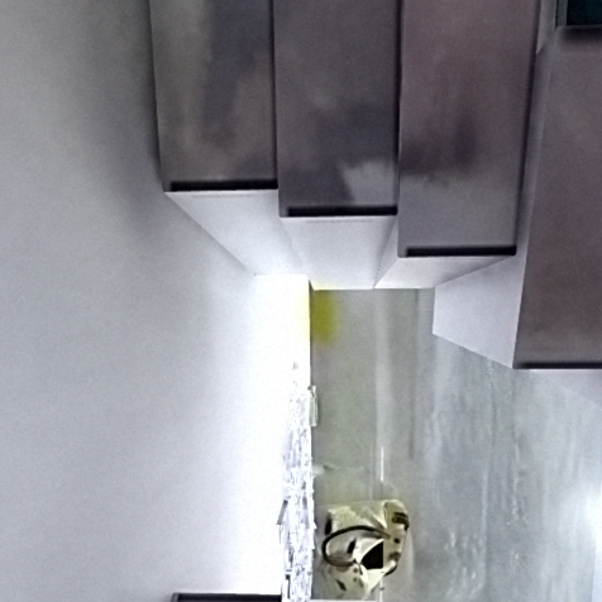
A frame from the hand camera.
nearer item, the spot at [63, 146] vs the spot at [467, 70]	The spot at [63, 146]
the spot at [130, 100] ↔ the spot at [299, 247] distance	8.7 centimeters
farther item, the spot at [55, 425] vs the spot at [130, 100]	The spot at [130, 100]
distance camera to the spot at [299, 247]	21.9 centimeters
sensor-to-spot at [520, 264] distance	15.9 centimeters
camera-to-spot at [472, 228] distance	16.8 centimeters
